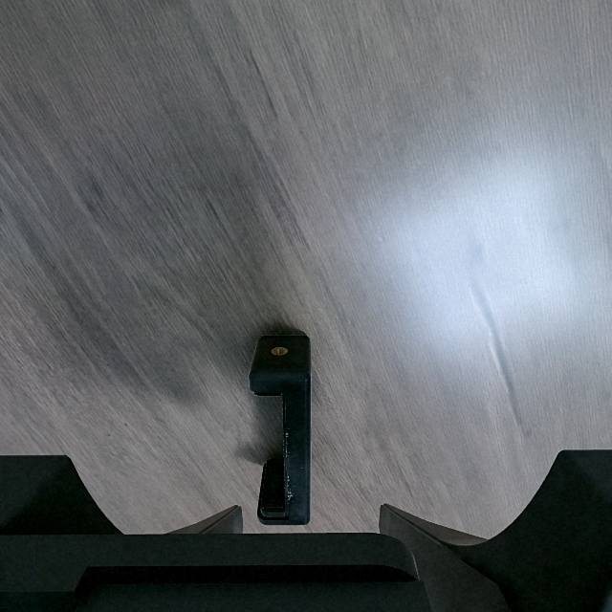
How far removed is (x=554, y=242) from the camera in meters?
0.163

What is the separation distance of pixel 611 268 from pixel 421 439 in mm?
118

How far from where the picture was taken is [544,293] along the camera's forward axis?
171 millimetres

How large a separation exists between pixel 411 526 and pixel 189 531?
0.059 metres

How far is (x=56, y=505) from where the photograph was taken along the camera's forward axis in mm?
45

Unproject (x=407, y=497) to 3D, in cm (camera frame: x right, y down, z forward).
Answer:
(5.8, 10.9, 21.8)

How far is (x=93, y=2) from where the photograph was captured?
0.132 meters

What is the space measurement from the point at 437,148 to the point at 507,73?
3.4cm

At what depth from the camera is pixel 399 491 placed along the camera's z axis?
21.6 centimetres

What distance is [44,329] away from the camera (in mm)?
179

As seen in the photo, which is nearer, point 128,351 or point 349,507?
point 128,351

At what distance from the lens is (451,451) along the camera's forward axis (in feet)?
0.674

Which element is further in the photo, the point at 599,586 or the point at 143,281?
the point at 143,281

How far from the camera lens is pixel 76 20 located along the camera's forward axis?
13.4 centimetres

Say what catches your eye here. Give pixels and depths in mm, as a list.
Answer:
- black bracket [274,361]: 154 mm

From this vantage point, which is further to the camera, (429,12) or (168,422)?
(168,422)

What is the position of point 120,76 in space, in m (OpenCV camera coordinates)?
(-0.067, -0.084, 0.140)

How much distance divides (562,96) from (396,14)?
2.69 inches
